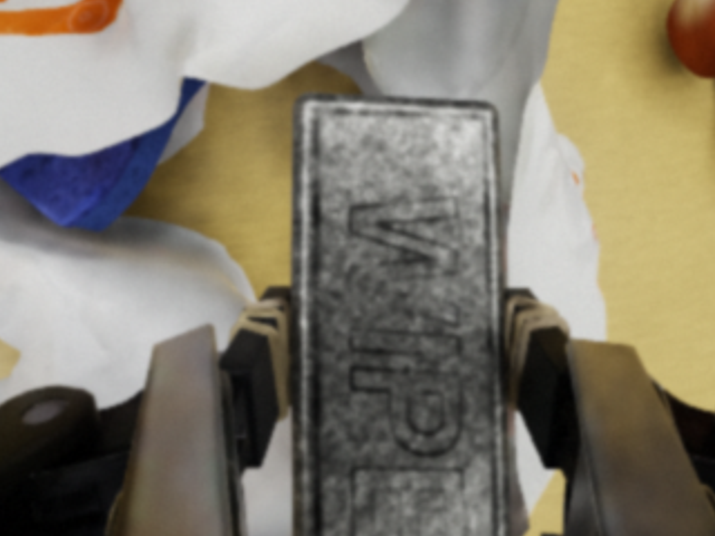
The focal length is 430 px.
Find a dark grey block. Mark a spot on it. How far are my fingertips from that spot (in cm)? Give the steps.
Where the fingertips would meet: at (394, 317), depth ~ 11.7 cm
Dark grey block: at (416, 204), depth ~ 9.8 cm
Forward = object depth - fingertip depth = 9.8 - 11.7 = -1.9 cm
Right of the fingertips ~ 0.5 cm
Down from the fingertips ~ -2.9 cm
Distance = sqrt(forward**2 + right**2 + down**2) = sqrt((-1.9)**2 + 0.5**2 + (-2.9)**2) = 3.5 cm
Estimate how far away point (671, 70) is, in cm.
33.5
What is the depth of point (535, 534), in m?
0.312
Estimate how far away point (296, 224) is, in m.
0.094
